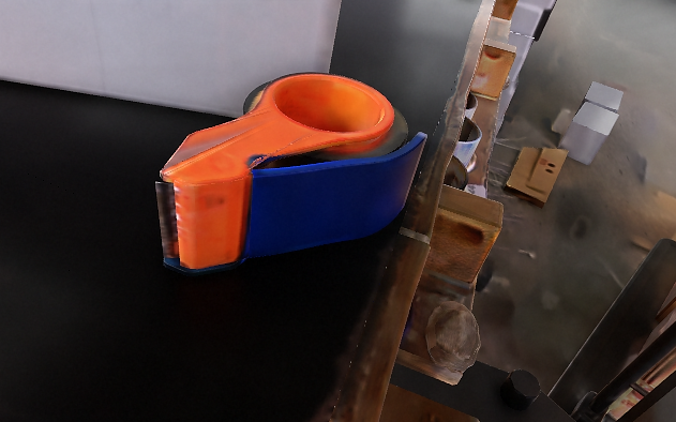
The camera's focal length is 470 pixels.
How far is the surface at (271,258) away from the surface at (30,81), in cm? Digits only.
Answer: 25
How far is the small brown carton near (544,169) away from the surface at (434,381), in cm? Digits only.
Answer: 140
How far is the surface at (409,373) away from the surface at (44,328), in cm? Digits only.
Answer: 71
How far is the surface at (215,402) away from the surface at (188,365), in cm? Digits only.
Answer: 2
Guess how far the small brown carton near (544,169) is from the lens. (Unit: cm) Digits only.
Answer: 195
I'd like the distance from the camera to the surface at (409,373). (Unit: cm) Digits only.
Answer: 83
